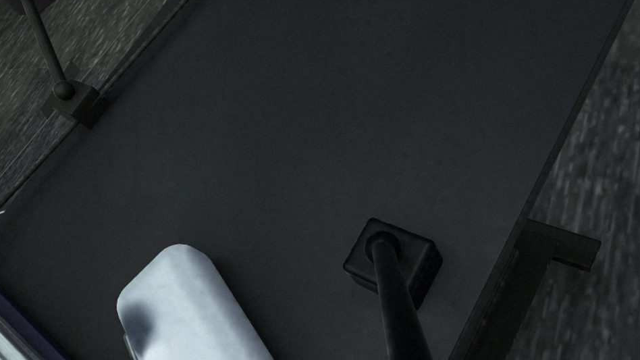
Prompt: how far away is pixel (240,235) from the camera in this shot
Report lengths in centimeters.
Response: 51.1

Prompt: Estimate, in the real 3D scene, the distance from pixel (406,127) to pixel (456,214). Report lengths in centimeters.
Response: 10.6

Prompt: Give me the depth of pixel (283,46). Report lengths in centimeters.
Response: 63.0

